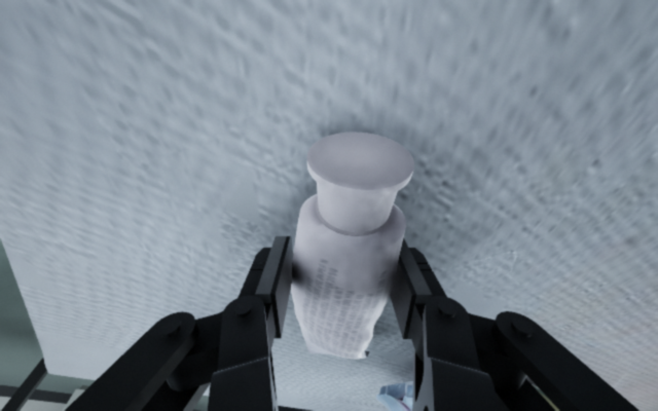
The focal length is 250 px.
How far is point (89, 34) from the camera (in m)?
0.08
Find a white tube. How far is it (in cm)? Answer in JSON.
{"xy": [344, 318], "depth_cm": 11.1}
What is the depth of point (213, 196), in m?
0.12
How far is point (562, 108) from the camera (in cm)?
9.1
